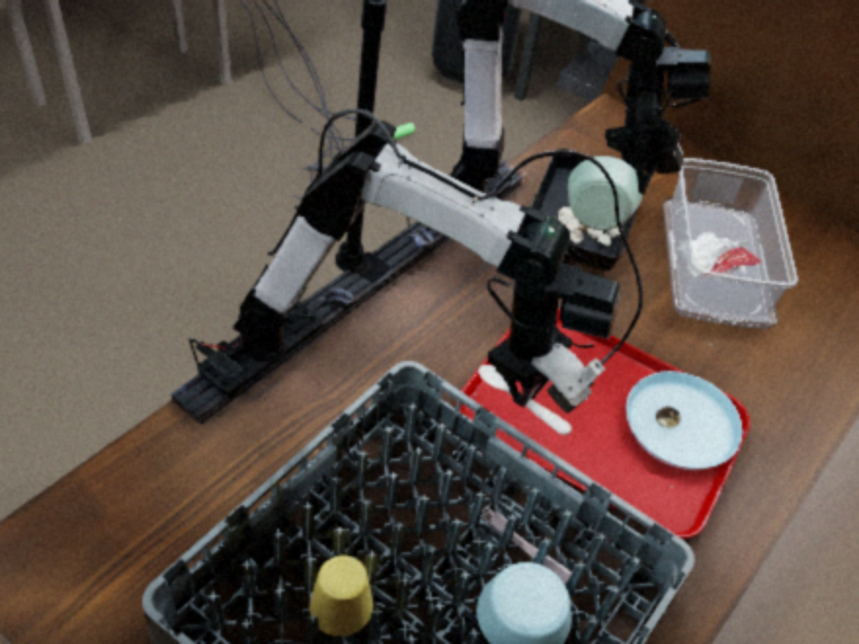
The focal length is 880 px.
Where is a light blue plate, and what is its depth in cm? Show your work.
Location: (711, 416)
Edges: (642, 380), (724, 462)
Apparent size = sqrt((724 - 642)**2 + (462 - 380)**2) = 116 px
True size ~ 18.1 cm
Depth = focal length * true size / apparent size = 880 * 18.1 / 116 = 137.3 cm
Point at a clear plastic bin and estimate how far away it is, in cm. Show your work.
Location: (736, 188)
Edges: (673, 243), (786, 231)
Apparent size = sqrt((786 - 673)**2 + (243 - 231)**2) = 114 px
True size ~ 20.0 cm
Depth = focal length * true size / apparent size = 880 * 20.0 / 114 = 154.4 cm
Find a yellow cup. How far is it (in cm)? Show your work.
Location: (346, 590)
Edges: (312, 596), (370, 596)
Apparent size = 370 - 312 = 58 px
True size ~ 6.8 cm
Depth = focal length * true size / apparent size = 880 * 6.8 / 58 = 103.2 cm
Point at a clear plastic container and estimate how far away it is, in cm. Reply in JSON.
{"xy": [688, 313], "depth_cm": 155.6}
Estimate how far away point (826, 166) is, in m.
1.743
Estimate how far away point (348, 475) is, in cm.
124.9
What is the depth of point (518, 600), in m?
1.060
